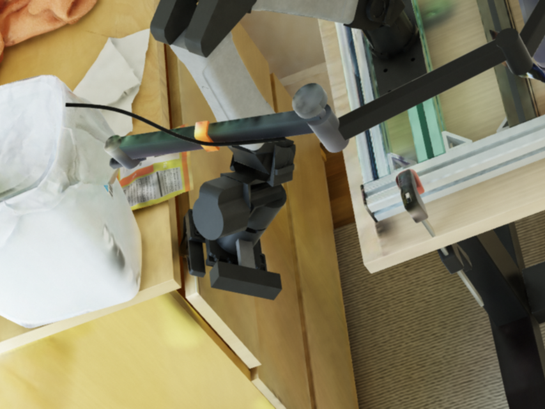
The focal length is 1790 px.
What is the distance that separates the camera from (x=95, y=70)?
2.637 metres

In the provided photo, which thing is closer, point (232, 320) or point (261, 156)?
point (261, 156)

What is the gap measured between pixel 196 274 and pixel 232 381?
0.913 ft

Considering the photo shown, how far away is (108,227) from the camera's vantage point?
2.271 m

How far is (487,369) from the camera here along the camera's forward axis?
299.1 centimetres

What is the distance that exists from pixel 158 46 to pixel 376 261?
1.830 ft

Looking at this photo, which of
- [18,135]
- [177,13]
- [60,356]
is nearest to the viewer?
[177,13]

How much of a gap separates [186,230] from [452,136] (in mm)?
377

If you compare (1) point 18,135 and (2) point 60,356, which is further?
(2) point 60,356

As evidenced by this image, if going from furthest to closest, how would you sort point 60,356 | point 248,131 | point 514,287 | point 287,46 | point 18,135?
1. point 287,46
2. point 514,287
3. point 60,356
4. point 18,135
5. point 248,131

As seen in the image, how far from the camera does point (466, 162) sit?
2.258m

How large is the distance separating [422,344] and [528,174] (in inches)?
34.33

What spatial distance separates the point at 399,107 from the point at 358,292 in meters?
1.383

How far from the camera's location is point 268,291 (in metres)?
2.314

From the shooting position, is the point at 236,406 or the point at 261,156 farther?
the point at 236,406

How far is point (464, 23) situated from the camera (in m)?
2.445

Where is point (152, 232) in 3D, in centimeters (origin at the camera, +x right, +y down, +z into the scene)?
(-16.3, 3.8, 243.4)

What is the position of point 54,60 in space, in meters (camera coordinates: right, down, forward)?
(-0.332, -0.219, 2.728)

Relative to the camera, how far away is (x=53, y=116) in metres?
2.294

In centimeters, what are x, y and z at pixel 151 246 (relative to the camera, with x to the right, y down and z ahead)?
(-16.3, 5.7, 241.9)

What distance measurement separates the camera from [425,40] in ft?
8.026

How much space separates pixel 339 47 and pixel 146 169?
1.037 ft

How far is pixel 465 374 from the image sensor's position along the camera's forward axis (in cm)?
300.5
